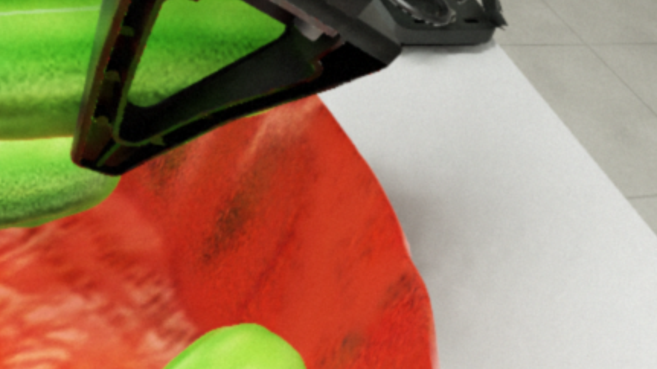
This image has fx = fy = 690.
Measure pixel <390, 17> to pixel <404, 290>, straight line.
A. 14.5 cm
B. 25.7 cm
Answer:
B
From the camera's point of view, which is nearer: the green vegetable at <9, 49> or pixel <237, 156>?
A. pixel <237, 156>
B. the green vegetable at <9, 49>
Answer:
B
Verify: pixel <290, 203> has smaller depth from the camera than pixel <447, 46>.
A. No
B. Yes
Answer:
B
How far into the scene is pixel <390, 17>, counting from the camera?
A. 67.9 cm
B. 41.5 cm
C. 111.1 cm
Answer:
B
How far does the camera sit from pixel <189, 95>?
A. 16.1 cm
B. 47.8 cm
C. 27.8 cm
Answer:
A
